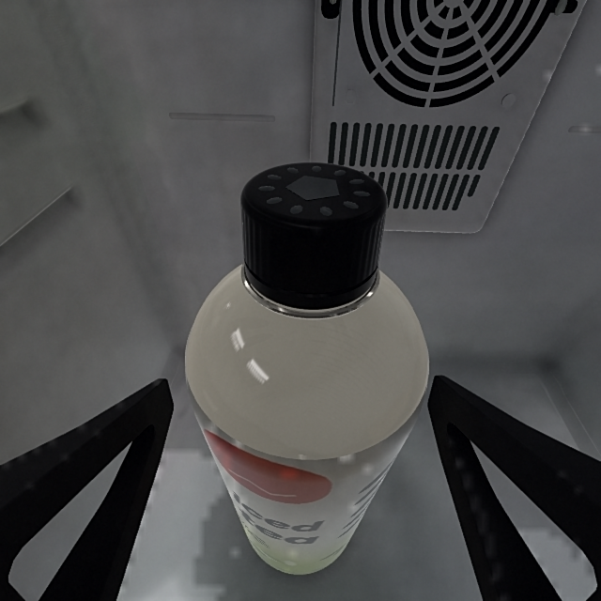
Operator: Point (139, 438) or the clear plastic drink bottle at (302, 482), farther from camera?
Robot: point (139, 438)
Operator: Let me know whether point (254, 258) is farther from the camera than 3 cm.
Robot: yes
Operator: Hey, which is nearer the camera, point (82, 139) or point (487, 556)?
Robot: point (487, 556)
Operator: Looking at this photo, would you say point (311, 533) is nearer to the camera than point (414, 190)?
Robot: yes
